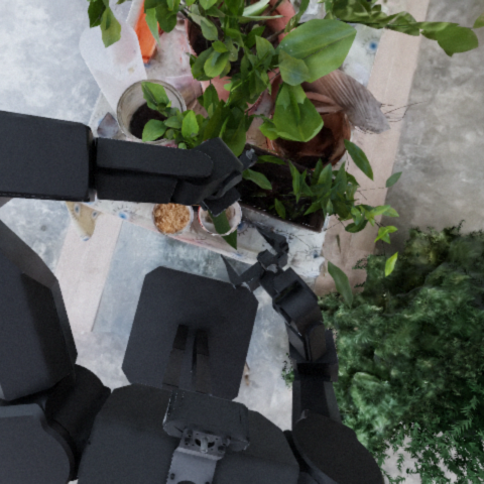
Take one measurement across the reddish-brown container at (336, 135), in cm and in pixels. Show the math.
Physical size ≈ 12.2 cm
Endpoints: (332, 113), (340, 155)
Size in the image = √((340 − 332)² + (155 − 113)²) = 43 px
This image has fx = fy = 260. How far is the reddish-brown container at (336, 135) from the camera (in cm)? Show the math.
Depth = focal length × physical size / size in the image = 260 × 12.2 / 43 = 73.8 cm
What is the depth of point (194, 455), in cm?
31.5
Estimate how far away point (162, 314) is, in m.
1.343
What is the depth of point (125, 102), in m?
0.673
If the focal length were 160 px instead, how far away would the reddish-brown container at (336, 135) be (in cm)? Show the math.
Depth = focal length × physical size / size in the image = 160 × 12.2 / 43 = 45.4 cm
